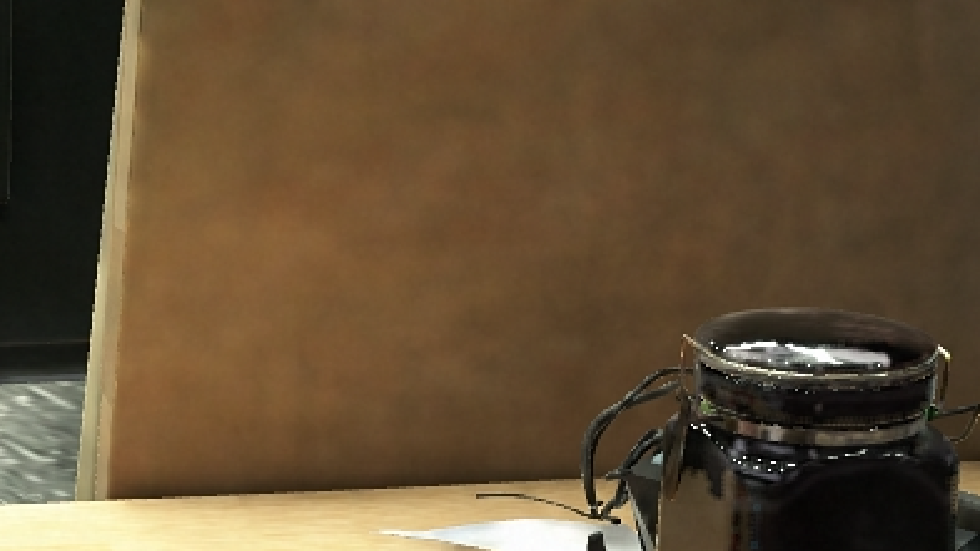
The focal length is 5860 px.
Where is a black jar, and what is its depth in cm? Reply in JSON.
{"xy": [811, 457], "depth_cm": 261.3}
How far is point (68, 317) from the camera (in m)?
3.87
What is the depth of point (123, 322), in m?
2.98
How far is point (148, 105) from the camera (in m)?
2.93
